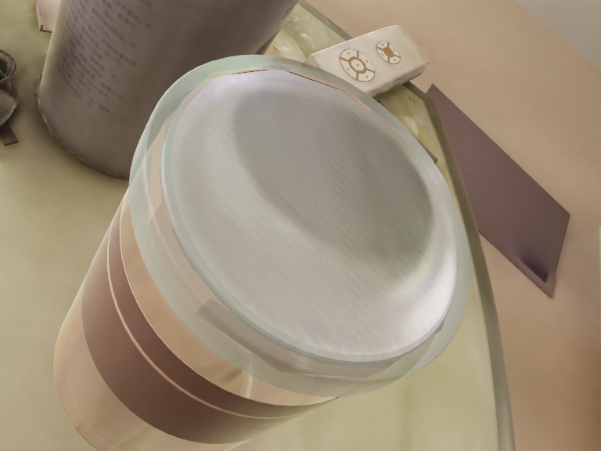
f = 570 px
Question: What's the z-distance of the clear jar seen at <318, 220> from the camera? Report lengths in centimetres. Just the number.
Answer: 15.9

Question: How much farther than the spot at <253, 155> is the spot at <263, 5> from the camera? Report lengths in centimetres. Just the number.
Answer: 7.3

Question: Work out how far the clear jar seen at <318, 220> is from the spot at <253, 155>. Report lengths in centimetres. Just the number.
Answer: 2.6

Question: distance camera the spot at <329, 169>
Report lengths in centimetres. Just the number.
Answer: 17.2

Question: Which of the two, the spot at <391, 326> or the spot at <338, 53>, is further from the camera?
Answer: spot at <338, 53>

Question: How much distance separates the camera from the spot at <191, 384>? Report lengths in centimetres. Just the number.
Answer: 16.2

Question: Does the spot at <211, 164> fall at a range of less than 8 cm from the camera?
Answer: nope

